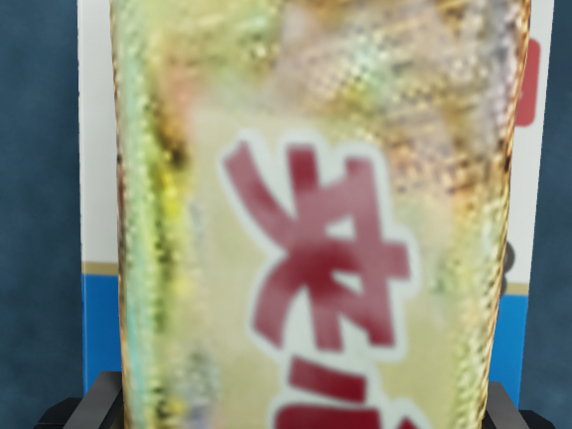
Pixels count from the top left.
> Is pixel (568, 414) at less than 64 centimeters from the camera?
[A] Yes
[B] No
[A]
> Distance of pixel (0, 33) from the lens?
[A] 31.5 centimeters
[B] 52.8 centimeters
[A]
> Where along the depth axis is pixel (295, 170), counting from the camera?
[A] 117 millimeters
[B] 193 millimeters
[A]
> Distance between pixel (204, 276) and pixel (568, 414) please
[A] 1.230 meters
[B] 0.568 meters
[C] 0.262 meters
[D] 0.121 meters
[C]
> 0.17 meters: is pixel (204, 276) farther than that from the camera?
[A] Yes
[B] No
[B]
